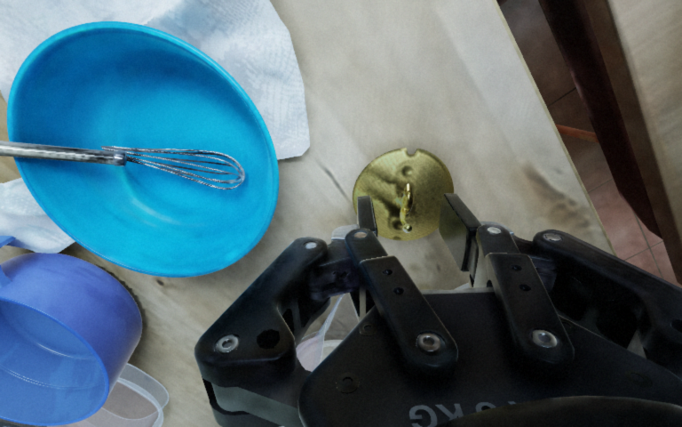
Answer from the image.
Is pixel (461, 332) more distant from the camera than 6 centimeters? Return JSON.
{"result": true}
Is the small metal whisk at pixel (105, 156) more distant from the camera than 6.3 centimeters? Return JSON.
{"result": true}
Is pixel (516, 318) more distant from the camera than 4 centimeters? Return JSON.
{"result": true}
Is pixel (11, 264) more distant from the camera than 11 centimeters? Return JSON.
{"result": true}
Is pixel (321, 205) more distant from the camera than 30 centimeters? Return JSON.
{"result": false}
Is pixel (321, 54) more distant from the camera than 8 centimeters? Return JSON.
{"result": true}
